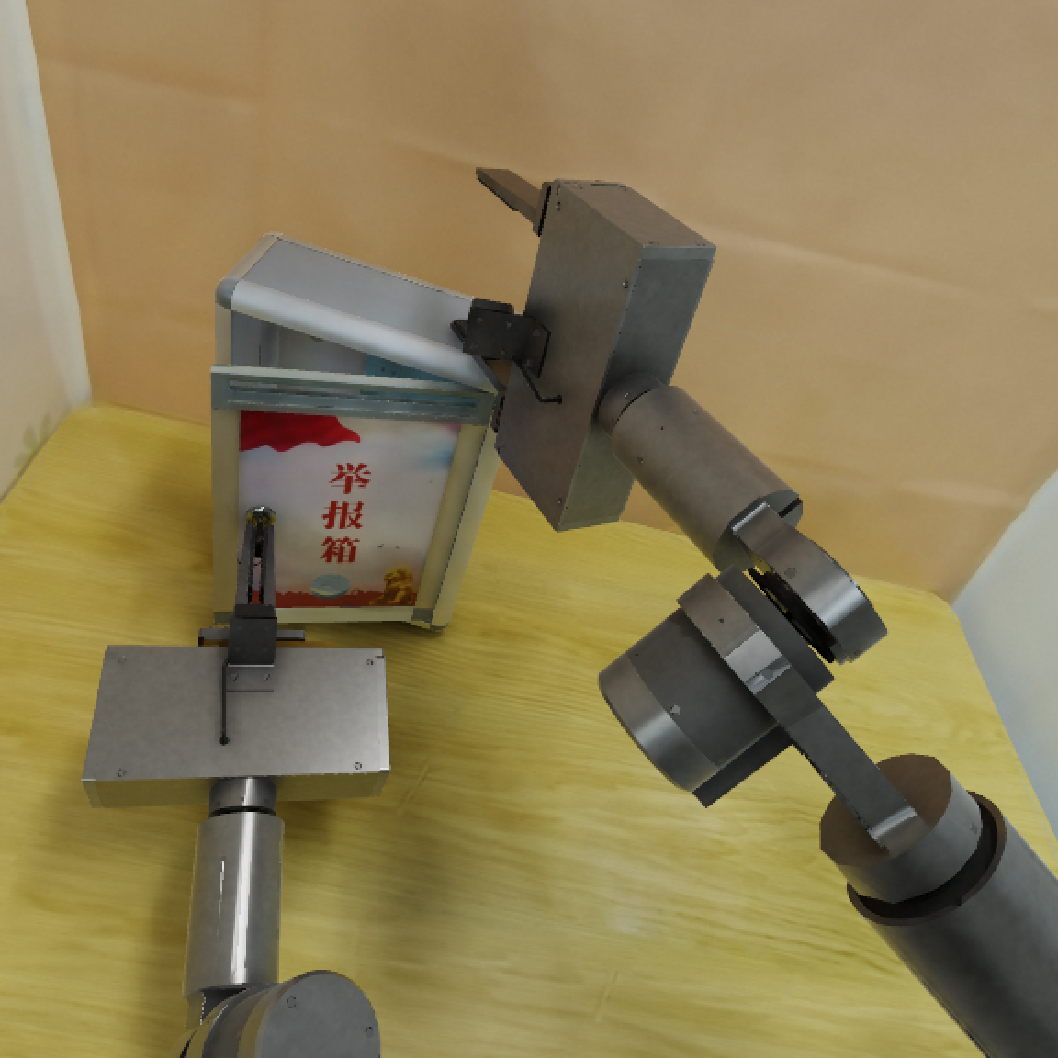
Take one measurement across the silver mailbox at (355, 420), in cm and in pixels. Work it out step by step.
Actual size ≈ 29.0 cm
Endpoints: (349, 620), (361, 260)
Size in the image = sqrt((361 - 349)^2 + (620 - 260)^2) = 360 px
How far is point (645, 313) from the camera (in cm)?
38.1
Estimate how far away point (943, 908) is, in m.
0.311
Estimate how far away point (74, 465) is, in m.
0.767
